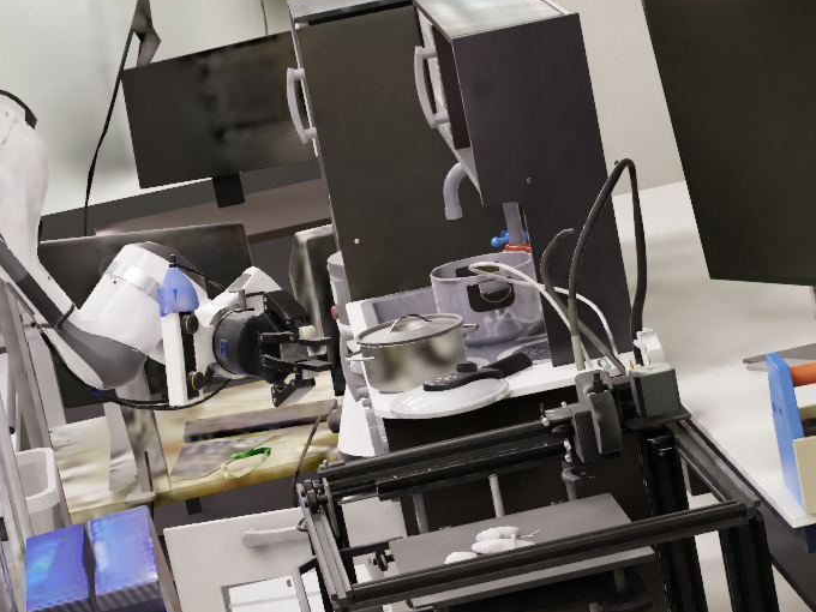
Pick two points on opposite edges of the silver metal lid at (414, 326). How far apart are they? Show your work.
True size ≈ 12.2 cm
Opposite edges: (354, 339), (462, 317)
Size in pixels = sqrt((462 - 354)^2 + (339 - 317)^2) = 110 px
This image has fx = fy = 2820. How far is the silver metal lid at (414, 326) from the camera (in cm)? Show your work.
Depth = focal length * true size / size in pixels = 2820 * 12.2 / 110 = 312.8 cm
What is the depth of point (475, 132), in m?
2.995
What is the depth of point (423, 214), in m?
3.618
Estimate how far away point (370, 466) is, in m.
2.854
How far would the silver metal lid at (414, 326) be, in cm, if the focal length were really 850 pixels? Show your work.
Depth = focal length * true size / size in pixels = 850 * 12.2 / 110 = 94.3 cm
